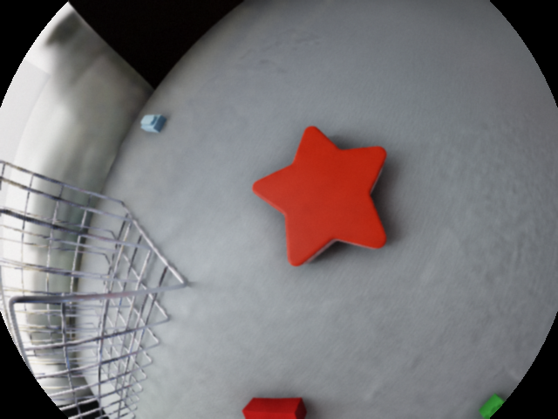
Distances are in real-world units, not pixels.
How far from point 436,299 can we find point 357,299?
1.57 inches

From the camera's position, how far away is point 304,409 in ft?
0.24

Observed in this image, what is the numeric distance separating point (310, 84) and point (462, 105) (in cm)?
10.1

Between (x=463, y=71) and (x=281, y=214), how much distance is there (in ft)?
0.55

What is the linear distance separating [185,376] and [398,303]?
0.15m

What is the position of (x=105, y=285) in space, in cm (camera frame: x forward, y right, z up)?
(14.6, -17.6, -7.7)

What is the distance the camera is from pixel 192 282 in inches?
4.46

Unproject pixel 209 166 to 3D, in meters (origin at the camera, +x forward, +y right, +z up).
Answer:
(0.126, -0.045, 0.028)

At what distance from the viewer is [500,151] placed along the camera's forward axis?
0.07 metres

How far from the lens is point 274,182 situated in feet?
0.29

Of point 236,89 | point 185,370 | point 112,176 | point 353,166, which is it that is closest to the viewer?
point 353,166

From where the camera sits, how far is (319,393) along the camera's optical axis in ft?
0.25

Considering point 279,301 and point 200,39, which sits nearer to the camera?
point 279,301

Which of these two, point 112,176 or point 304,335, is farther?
point 112,176

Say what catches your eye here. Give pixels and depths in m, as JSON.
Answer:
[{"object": "red star block", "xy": [347, 211], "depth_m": 0.075}, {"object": "wire rack", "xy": [68, 298], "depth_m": 0.041}, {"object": "light blue toy block", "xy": [156, 125], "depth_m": 0.153}]

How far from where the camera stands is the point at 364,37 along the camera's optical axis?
0.11 meters

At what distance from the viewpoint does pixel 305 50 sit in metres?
0.12

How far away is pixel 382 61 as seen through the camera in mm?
101
